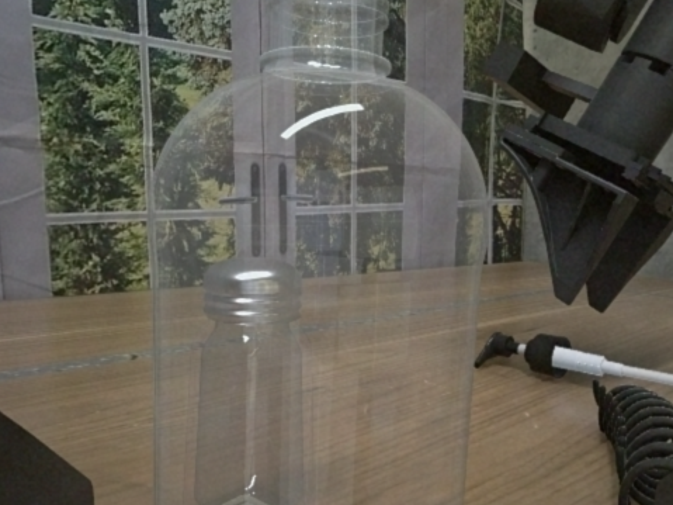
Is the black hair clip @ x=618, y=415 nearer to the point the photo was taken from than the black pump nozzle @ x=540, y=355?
Yes
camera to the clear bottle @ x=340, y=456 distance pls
About 9.7 cm
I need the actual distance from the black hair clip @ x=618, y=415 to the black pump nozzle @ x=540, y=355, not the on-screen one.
About 13.7 cm
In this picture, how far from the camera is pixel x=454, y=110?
About 107.6 cm
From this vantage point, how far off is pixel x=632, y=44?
About 38.5 cm
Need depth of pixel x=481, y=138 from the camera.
About 114.2 cm
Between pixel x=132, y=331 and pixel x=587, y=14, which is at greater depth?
Pixel x=132, y=331
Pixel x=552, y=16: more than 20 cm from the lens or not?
Yes
